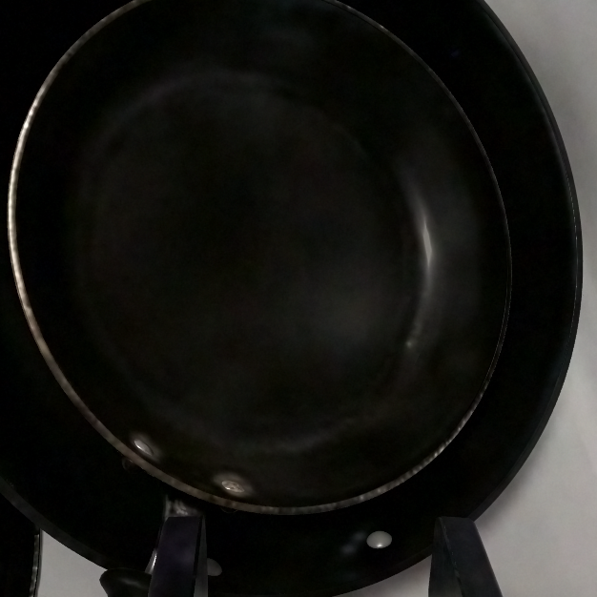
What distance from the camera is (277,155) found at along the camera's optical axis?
0.321 m

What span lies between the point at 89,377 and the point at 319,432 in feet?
0.317

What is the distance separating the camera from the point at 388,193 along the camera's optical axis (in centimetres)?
34.3

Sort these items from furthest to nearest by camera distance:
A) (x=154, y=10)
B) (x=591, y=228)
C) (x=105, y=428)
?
(x=591, y=228) > (x=154, y=10) > (x=105, y=428)

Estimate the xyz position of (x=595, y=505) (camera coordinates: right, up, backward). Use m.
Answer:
(0.154, -0.108, -0.400)

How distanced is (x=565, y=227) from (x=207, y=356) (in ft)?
0.548

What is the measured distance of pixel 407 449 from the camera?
29.5cm

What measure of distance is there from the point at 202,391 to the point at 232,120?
113 mm

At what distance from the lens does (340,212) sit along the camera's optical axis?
33.0cm

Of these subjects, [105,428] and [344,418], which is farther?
[344,418]

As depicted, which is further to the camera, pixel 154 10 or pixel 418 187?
pixel 418 187

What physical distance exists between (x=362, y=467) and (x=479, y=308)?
0.087 m

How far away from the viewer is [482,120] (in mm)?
353

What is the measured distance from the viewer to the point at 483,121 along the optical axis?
1.157 ft

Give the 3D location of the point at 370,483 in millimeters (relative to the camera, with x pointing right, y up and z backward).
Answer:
(26, -68, -281)

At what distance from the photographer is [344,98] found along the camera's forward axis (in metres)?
0.336

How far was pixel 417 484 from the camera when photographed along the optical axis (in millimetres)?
319
